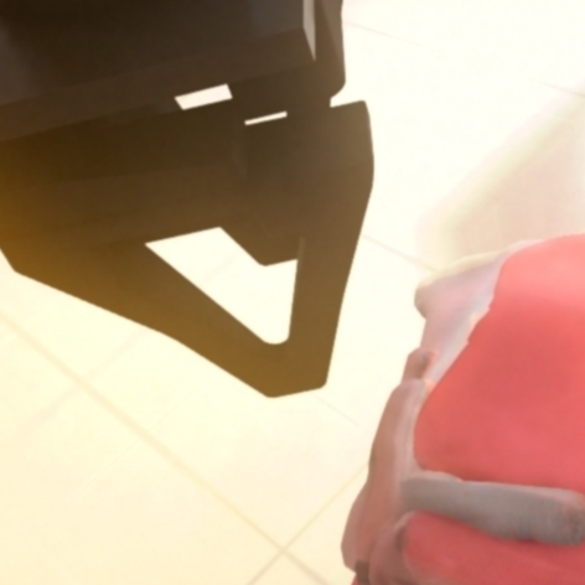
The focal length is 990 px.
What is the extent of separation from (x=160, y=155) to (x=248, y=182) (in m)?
0.016

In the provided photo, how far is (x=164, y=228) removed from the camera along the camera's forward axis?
16.8 cm

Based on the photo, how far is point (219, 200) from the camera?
164 millimetres

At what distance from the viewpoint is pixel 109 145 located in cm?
17.4

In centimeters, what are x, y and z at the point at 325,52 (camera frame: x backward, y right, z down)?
(-16.9, 0.6, -4.1)

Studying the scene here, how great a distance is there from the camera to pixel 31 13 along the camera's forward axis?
0.164 meters

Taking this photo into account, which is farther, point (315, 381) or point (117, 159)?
point (315, 381)

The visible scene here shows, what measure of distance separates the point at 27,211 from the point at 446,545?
200 mm

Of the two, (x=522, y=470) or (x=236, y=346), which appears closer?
(x=236, y=346)

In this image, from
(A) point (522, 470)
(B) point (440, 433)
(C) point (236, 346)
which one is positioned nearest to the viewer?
(C) point (236, 346)

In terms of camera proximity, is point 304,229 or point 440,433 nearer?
point 304,229

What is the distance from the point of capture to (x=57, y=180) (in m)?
0.163

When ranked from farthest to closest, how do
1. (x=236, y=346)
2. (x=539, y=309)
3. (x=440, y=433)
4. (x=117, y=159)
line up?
(x=539, y=309)
(x=440, y=433)
(x=236, y=346)
(x=117, y=159)

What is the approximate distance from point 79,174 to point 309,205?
0.127ft

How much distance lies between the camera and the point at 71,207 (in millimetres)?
166

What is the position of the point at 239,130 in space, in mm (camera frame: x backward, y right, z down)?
(-170, -9, -28)

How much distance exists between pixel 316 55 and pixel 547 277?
23.7 centimetres

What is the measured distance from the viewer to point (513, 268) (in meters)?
0.396

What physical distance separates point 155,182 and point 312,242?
0.102 ft

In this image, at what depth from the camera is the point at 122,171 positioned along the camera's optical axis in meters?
0.166

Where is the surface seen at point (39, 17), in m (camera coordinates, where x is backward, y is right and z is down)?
(-0.164, -0.042, -0.045)

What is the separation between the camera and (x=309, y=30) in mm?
141
